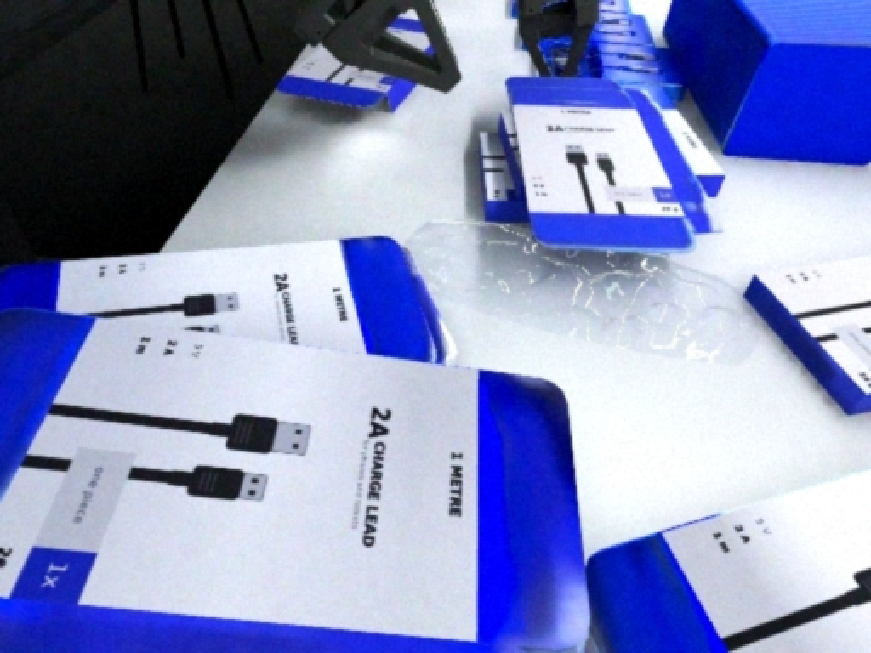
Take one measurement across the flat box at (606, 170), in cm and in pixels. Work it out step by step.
Physical span ≈ 12.3 cm
Edge pixels: (522, 170), (692, 170)
Apparent span = 692 − 522 = 170 px
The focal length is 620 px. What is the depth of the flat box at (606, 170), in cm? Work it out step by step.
Distance from the camera = focal length × physical span ÷ apparent span = 620 × 12.3 ÷ 170 = 44.9 cm
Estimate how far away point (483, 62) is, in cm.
68.0
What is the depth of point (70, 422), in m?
0.212
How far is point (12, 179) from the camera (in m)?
1.814
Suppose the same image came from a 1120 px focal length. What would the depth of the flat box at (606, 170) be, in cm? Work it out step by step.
Distance from the camera = focal length × physical span ÷ apparent span = 1120 × 12.3 ÷ 170 = 81.0 cm
